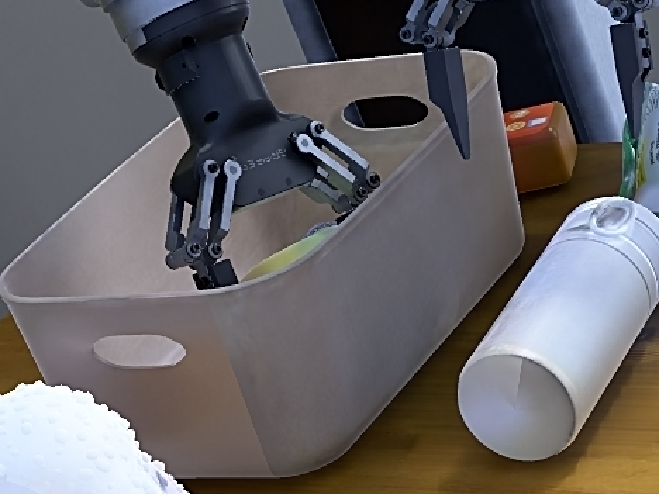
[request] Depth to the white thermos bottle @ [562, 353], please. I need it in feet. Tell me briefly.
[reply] Its depth is about 4.7 ft.
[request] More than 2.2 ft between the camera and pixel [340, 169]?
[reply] yep
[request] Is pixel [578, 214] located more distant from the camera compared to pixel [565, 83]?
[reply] nope
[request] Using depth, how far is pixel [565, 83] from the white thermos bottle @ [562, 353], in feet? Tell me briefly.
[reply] Close to 2.3 ft.
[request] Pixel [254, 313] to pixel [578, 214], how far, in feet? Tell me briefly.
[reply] The distance is about 0.7 ft.
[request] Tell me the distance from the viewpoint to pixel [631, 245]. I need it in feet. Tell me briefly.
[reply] 5.0 ft from the camera.
